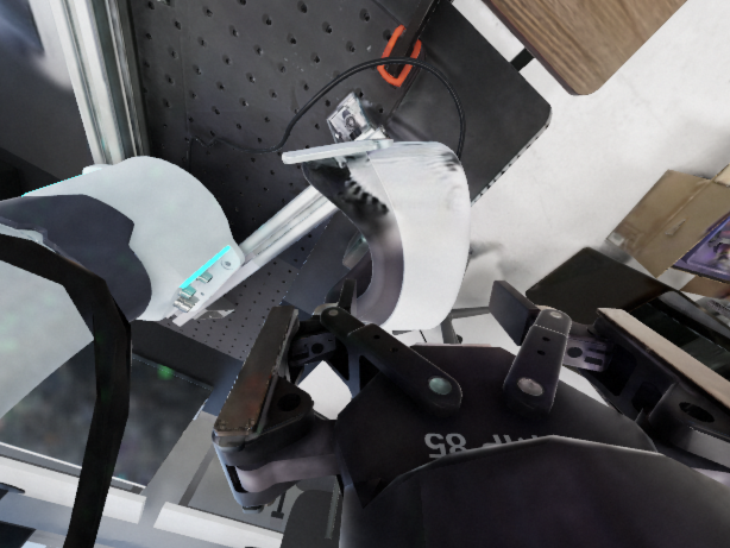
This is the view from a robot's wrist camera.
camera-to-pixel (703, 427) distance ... 0.06 m.
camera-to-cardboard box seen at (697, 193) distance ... 0.75 m.
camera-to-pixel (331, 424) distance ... 0.07 m.
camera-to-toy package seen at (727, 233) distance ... 0.73 m.
